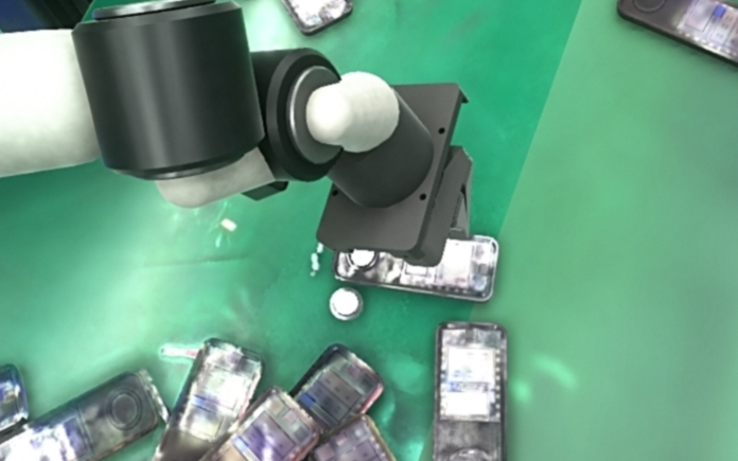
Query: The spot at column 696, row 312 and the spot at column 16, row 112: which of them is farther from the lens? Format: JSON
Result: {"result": "spot at column 696, row 312"}
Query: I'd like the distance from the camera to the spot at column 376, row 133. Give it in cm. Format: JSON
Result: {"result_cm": 37.9}
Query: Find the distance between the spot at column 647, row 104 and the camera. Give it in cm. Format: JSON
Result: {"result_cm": 59.5}
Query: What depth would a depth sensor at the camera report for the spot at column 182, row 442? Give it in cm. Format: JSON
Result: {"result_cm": 53.5}
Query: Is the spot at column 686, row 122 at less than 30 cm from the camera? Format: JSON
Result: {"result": false}
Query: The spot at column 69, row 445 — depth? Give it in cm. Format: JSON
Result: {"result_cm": 54.0}
